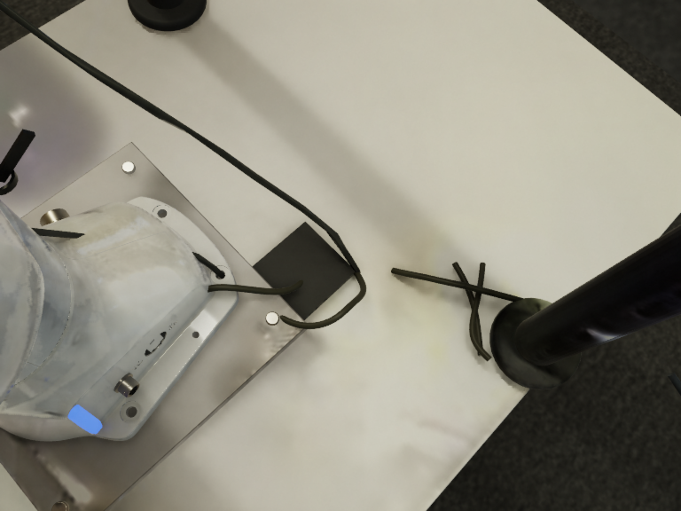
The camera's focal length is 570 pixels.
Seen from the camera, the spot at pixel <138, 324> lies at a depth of 407mm.
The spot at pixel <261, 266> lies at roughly 527mm from the camera.
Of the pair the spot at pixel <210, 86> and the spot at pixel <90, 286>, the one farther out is the spot at pixel <210, 86>.
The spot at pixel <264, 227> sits 550mm from the camera.
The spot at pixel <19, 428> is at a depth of 426mm.
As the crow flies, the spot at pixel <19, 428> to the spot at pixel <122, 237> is 162mm.
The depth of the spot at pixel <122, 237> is 425mm.
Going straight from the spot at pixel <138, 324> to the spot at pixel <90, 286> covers 46mm.
